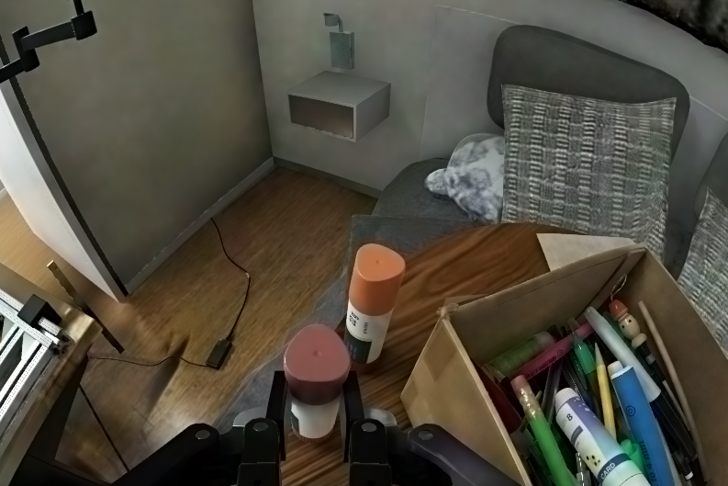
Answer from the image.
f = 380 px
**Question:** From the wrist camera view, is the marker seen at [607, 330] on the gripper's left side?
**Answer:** no

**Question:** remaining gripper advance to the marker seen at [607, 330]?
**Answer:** 0.042 m

